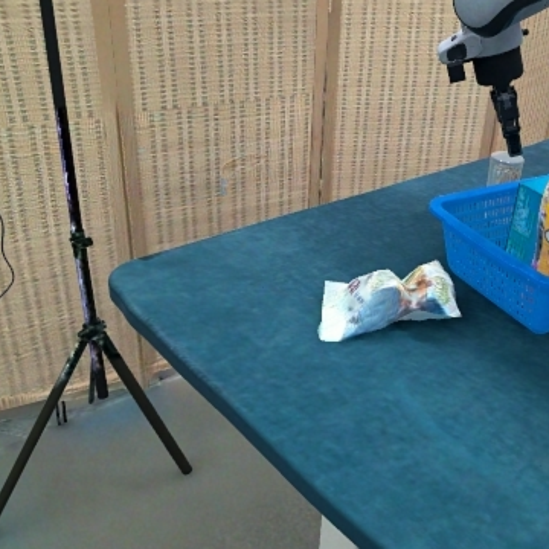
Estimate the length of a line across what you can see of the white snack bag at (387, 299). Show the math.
Actual size ≈ 17.3 cm
Opposite edges: (322, 312), (454, 286)
Apparent size = √((454 − 322)² + (312 − 286)²) = 135 px
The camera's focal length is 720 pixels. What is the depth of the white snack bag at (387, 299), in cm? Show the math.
Depth = focal length × actual size ÷ apparent size = 720 × 17.3 ÷ 135 = 92.3 cm
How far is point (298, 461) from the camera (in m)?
0.718
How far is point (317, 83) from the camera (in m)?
1.766
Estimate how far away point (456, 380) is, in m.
0.853
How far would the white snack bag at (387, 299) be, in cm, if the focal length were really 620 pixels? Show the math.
Depth = focal length × actual size ÷ apparent size = 620 × 17.3 ÷ 135 = 79.5 cm
